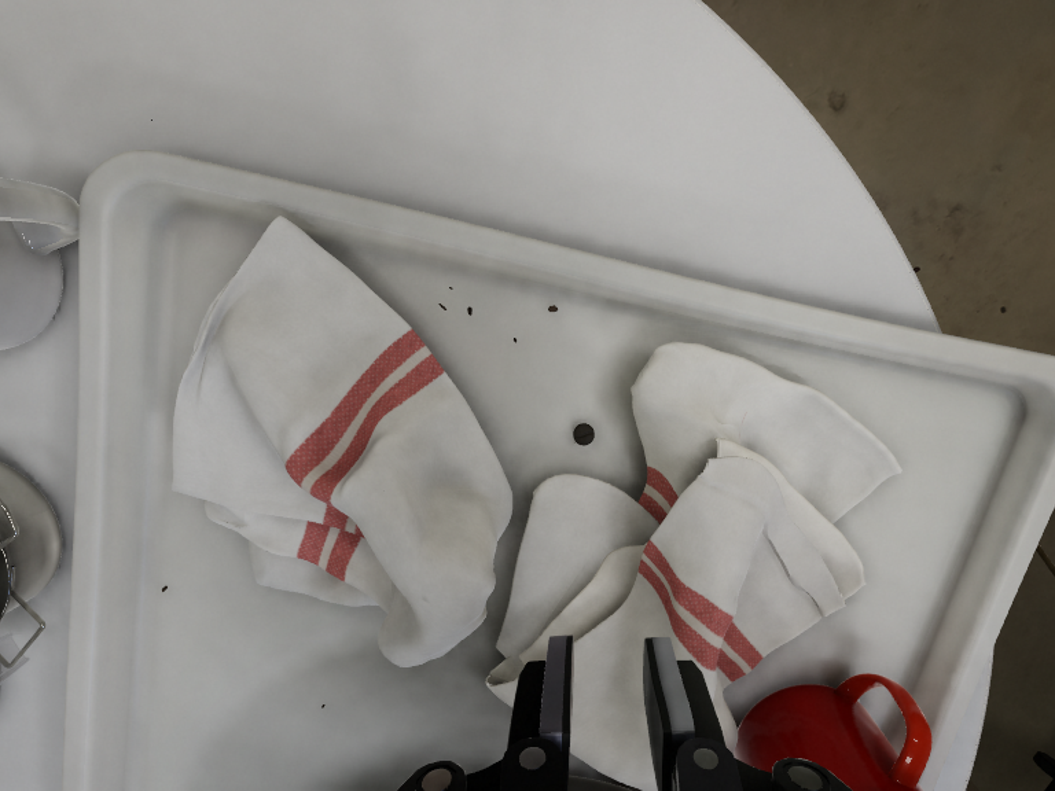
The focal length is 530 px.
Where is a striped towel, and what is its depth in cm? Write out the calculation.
Location: (388, 482)
Edges: (199, 329), (487, 597)
Size in the image = √((487 - 199)² + (597 - 329)²) = 393 px
Actual size ≈ 15.7 cm
Depth = focal length · actual size / size in the image = 530 · 15.7 / 393 = 21.2 cm
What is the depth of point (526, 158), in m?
0.246
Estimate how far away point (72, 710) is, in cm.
26.5
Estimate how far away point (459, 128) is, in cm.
24.3
